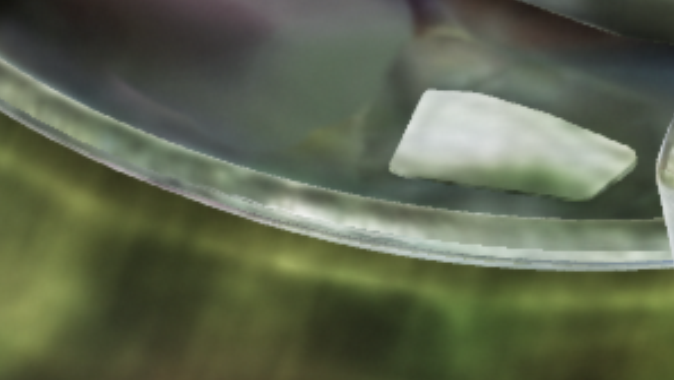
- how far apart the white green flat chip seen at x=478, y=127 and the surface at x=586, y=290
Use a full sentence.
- The distance separating the white green flat chip seen at x=478, y=127 and the surface at x=586, y=290 is roughly 3.0 cm.
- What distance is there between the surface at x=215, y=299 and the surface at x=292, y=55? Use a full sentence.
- The actual distance between the surface at x=215, y=299 and the surface at x=292, y=55 is close to 4.2 cm.
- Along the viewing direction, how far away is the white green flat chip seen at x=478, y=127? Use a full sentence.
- The distance between the lens and the white green flat chip seen at x=478, y=127 is 85.4 cm.
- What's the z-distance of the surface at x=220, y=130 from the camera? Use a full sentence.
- The image puts the surface at x=220, y=130 at a depth of 85.1 cm.
